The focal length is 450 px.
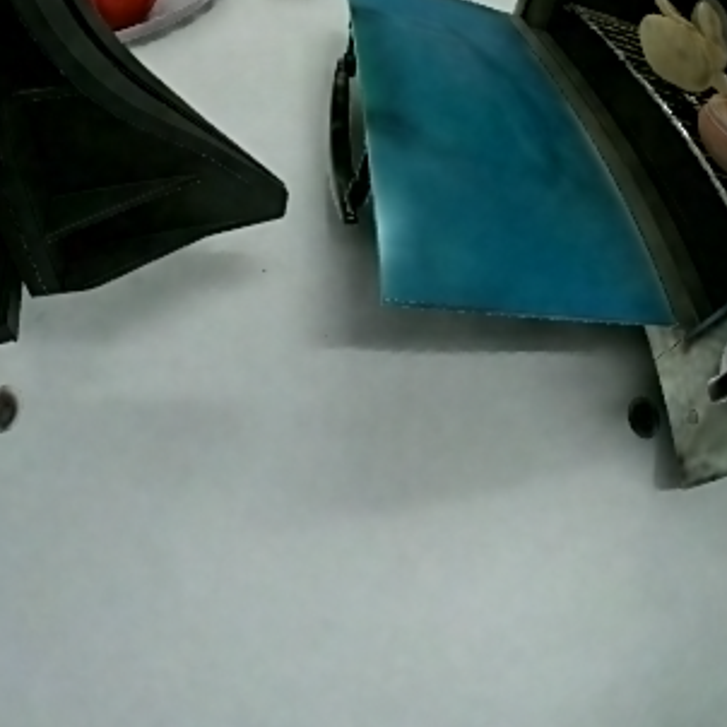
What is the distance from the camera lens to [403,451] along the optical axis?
179mm

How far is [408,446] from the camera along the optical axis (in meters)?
0.180

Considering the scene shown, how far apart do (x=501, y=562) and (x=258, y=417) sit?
116 millimetres

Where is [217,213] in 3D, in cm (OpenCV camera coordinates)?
(-4.5, -4.6, 12.7)

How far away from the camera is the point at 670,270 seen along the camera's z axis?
176mm

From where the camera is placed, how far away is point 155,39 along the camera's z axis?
27.7cm

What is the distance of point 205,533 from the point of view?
155 millimetres

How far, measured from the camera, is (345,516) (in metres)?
0.166

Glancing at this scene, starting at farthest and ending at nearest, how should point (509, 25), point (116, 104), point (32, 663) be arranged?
point (509, 25)
point (32, 663)
point (116, 104)

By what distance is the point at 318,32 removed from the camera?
301 millimetres

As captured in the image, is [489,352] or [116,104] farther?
[489,352]

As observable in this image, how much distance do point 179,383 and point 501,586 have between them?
0.515 feet

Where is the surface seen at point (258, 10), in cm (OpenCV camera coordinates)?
(-8.9, -32.4, 31.1)

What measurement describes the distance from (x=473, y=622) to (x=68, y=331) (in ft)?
0.704

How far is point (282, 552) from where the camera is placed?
0.158 metres

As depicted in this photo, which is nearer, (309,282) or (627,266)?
(627,266)

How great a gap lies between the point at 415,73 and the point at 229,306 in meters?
0.146
